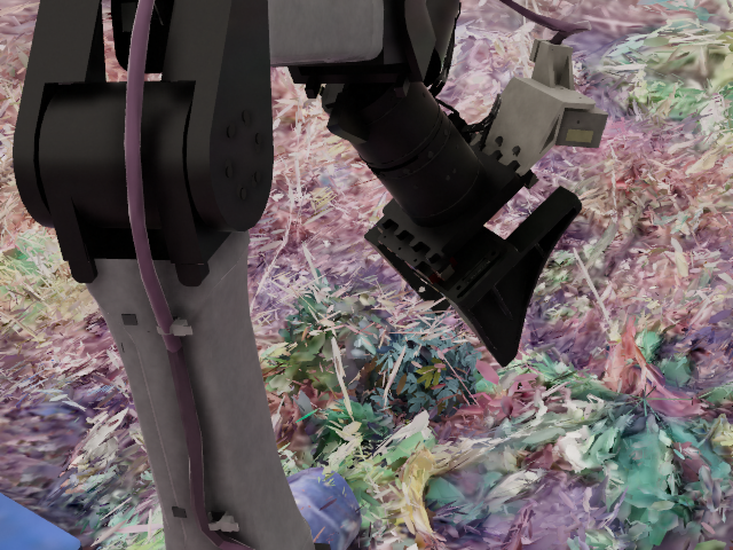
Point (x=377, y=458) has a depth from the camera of 107.2 centimeters.
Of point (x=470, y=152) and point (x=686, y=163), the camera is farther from point (x=686, y=163).
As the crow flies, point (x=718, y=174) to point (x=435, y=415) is 37.0 centimeters.
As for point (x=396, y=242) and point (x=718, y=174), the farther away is point (x=718, y=174).
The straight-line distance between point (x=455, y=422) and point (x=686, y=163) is 35.0 centimeters.
